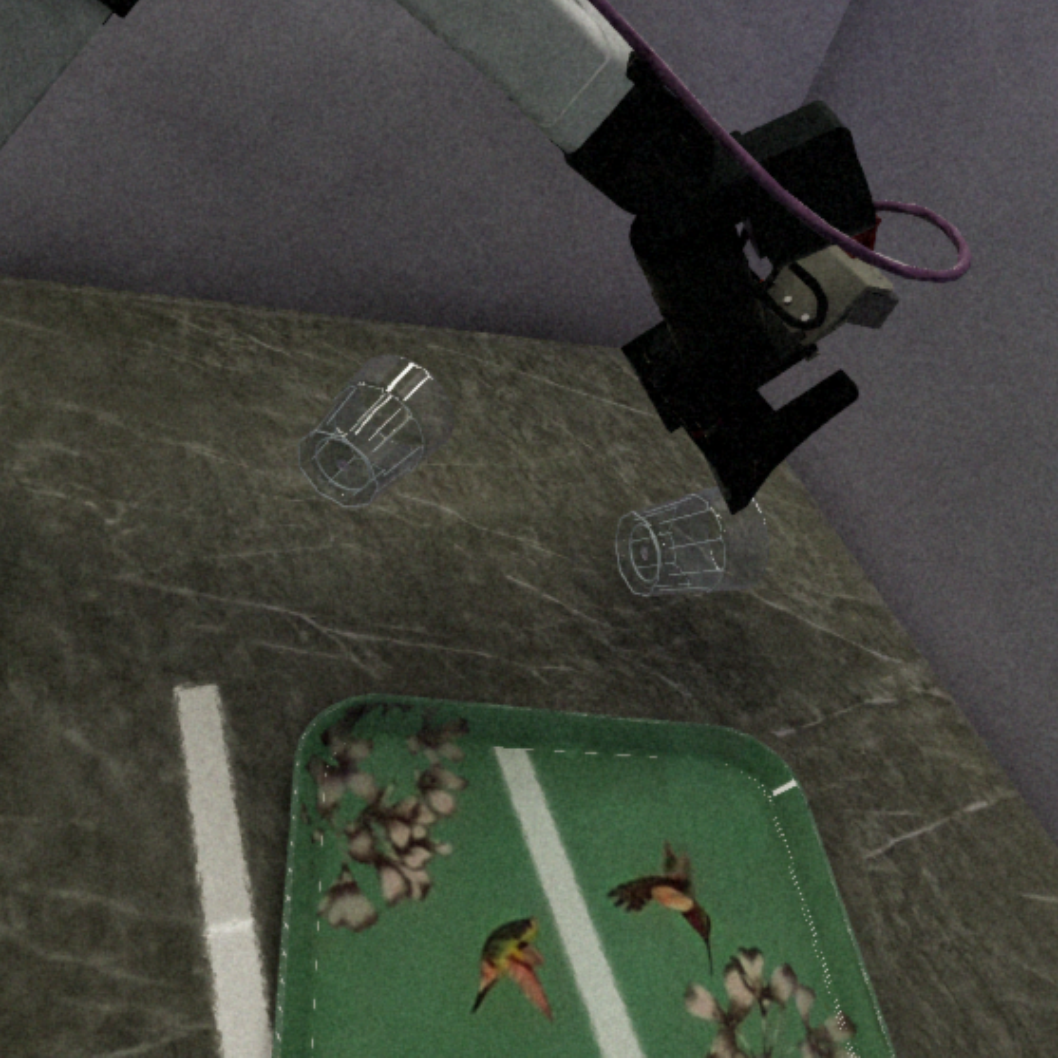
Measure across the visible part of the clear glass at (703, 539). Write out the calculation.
True size ≈ 11.5 cm
Endpoints: (615, 549), (769, 533)
Size in the image = √((769 − 615)² + (549 − 533)²) = 155 px
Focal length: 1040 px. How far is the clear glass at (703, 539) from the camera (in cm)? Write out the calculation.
Distance from the camera = focal length × true size / size in the image = 1040 × 11.5 / 155 = 77.2 cm
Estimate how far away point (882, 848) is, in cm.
67.3
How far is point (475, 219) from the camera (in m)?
0.959
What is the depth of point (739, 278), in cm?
58.2
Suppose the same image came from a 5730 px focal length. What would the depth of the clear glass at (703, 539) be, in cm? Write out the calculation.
Distance from the camera = focal length × true size / size in the image = 5730 × 11.5 / 155 = 425.1 cm
